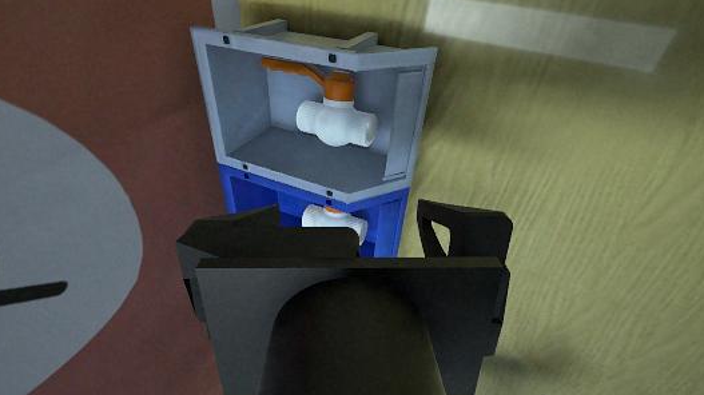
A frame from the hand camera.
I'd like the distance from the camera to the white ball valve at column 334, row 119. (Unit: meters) The camera is 0.287 m from the white ball valve at column 334, row 119.
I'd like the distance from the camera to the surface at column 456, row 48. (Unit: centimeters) It's 25.7 cm away.
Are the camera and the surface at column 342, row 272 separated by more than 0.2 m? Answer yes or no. No
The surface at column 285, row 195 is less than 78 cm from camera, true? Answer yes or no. Yes
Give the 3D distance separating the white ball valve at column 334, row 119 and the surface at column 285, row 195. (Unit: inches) Roughly 6.5 in in a straight line.
